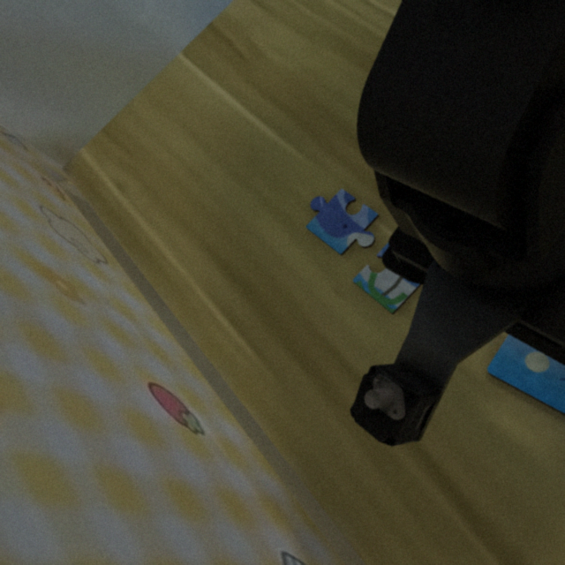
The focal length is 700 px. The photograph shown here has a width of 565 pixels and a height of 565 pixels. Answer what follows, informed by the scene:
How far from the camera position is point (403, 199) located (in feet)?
0.908

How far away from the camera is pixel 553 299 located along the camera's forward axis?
284 mm

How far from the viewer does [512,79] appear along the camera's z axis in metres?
0.203

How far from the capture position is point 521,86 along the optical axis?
20.1 centimetres

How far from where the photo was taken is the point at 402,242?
0.328 metres

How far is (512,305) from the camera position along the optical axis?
0.943ft

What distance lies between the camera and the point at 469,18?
0.701 ft

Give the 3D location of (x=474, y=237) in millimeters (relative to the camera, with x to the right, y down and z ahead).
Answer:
(70, -16, 256)

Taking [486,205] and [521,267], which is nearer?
[486,205]

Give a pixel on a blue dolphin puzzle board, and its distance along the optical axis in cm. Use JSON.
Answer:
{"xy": [536, 387], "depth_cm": 40.1}

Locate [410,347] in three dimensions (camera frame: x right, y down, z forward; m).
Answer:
(0.055, 0.028, 0.302)

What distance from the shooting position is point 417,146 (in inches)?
8.89

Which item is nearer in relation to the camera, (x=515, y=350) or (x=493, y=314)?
(x=493, y=314)

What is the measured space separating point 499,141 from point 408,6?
59mm

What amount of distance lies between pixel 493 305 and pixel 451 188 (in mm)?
84

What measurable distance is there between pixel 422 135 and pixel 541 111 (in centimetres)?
3.6

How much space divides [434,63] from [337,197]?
0.300 m
